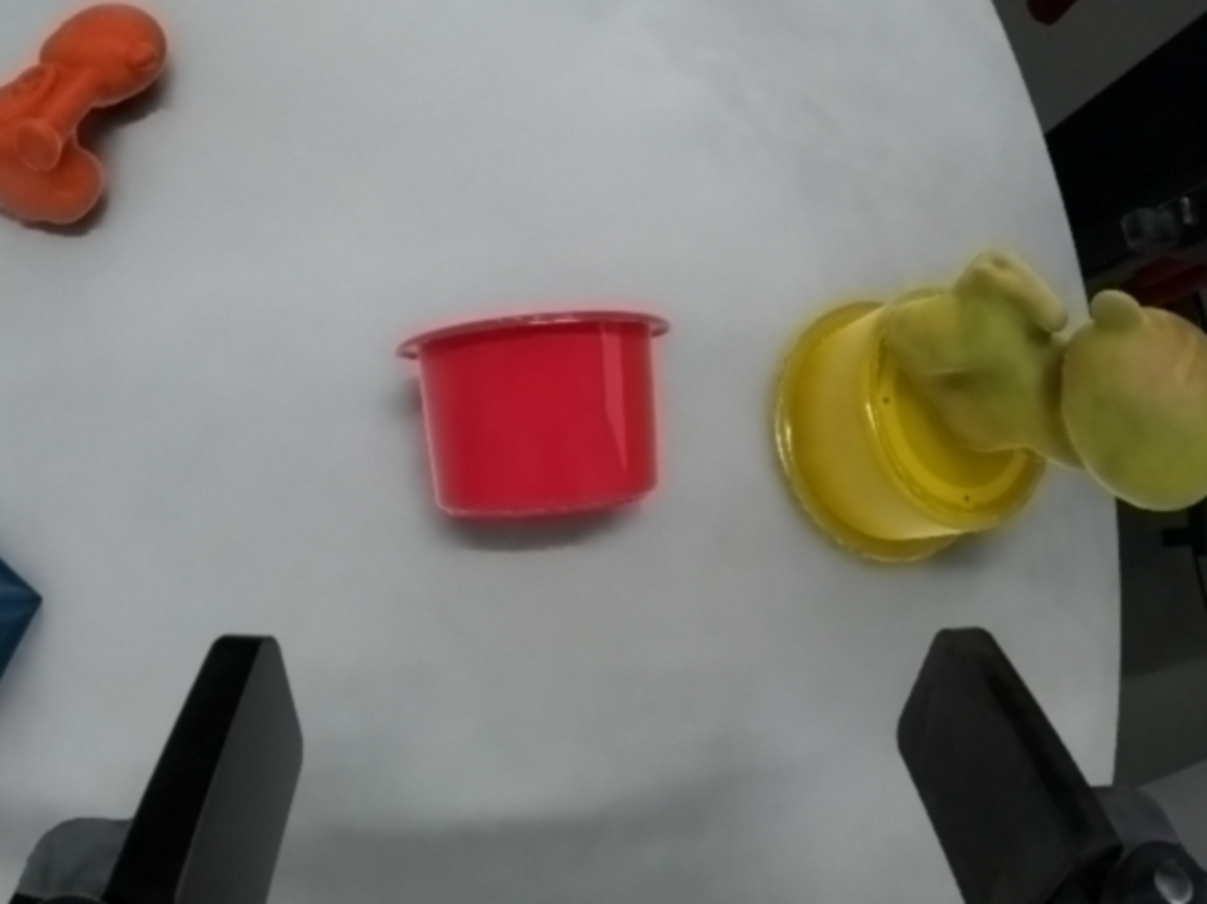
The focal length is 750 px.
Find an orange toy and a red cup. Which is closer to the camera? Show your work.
Orange toy: pixel (57, 175), depth ~ 18.6 cm
Red cup: pixel (589, 427), depth ~ 16.1 cm
Comparison: 16.1 < 18.6
Closer: red cup
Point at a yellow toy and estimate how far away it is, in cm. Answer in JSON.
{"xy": [1149, 448], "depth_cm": 11.1}
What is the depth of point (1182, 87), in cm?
21.8
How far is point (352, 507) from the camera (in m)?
0.217
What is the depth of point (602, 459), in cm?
16.4
